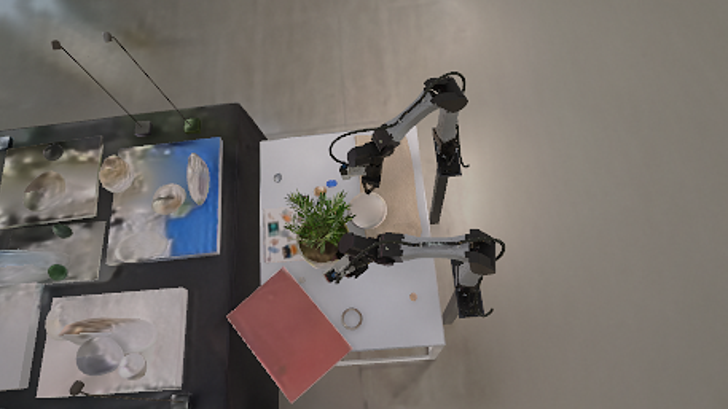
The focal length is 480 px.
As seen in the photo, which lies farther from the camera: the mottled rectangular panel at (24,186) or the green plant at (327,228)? mottled rectangular panel
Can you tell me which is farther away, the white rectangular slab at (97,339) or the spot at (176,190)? spot at (176,190)
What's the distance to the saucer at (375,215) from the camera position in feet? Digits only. 5.6
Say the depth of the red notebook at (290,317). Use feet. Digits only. 5.4
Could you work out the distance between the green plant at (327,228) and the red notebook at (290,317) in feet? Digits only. 1.1
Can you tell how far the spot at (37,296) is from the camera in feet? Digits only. 5.7
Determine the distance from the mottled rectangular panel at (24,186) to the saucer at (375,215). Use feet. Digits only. 4.8
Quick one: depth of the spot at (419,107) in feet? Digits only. 4.8
